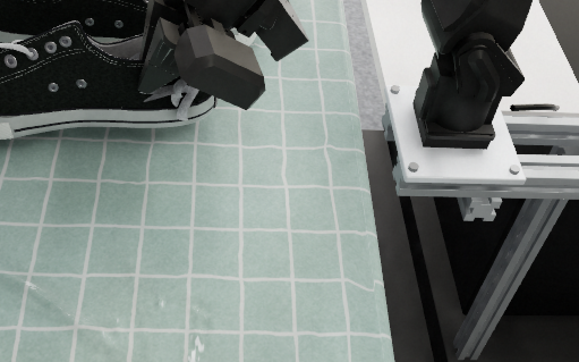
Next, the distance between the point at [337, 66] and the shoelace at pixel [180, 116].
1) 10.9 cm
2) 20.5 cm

2) 20.5 cm

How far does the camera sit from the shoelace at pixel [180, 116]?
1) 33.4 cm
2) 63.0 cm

2) 63.0 cm

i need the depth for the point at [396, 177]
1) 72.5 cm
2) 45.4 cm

1) 72.5 cm

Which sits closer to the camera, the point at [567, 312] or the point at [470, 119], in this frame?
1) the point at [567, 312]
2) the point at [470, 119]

2) the point at [470, 119]

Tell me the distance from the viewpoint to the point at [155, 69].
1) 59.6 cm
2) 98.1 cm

1) 59.6 cm

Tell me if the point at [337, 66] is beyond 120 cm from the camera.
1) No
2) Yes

1) No

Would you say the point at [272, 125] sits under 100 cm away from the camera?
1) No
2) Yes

2) Yes

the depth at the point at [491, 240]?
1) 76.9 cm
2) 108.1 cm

2) 108.1 cm

